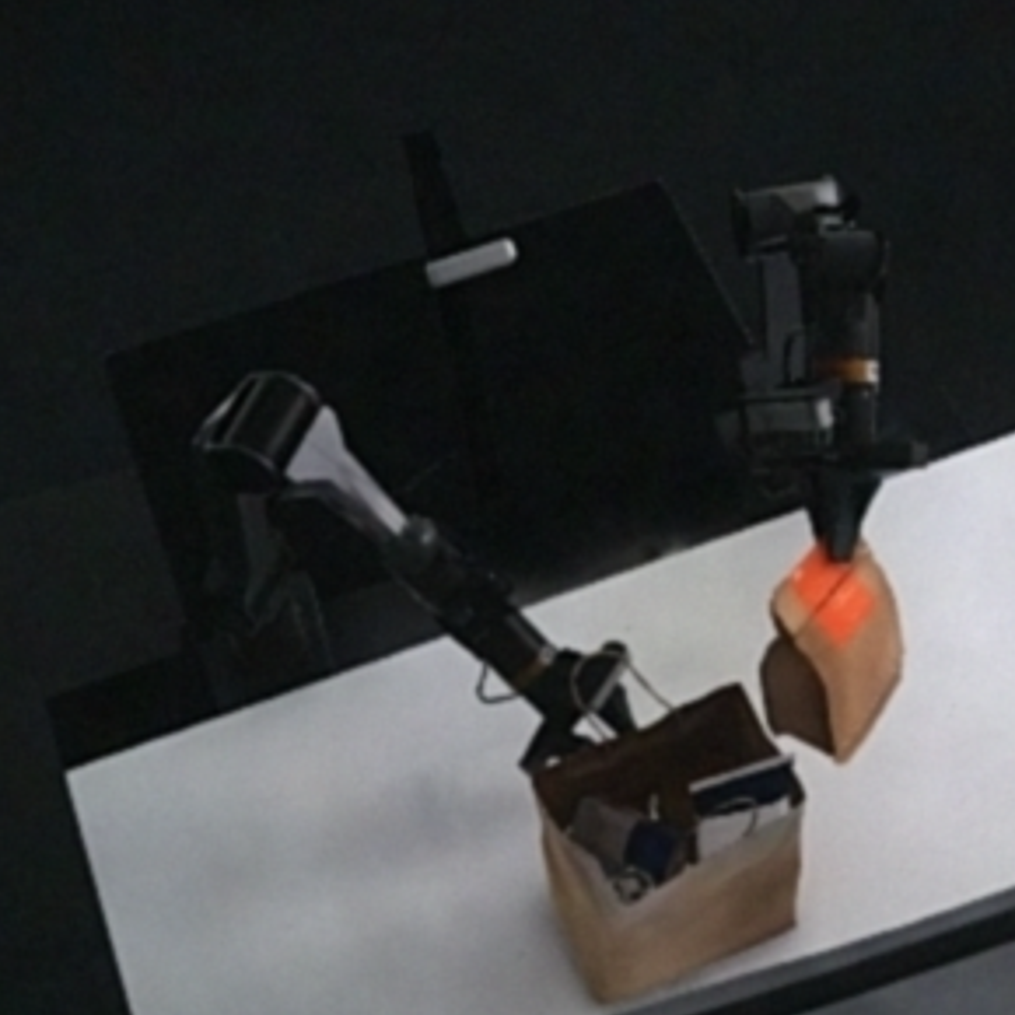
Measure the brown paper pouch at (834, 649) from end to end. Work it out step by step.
True size ≈ 15.1 cm
Edges: (818, 748), (848, 564)
Apparent size = √((848 − 818)² + (748 − 564)²) = 186 px
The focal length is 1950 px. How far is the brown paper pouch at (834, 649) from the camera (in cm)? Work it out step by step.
Distance = focal length × true size ÷ apparent size = 1950 × 15.1 ÷ 186 = 158.3 cm
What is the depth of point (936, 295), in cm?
318.2
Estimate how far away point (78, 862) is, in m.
2.701
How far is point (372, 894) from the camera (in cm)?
190.3
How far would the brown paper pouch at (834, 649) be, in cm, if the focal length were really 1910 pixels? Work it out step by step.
Distance = focal length × true size ÷ apparent size = 1910 × 15.1 ÷ 186 = 155.1 cm
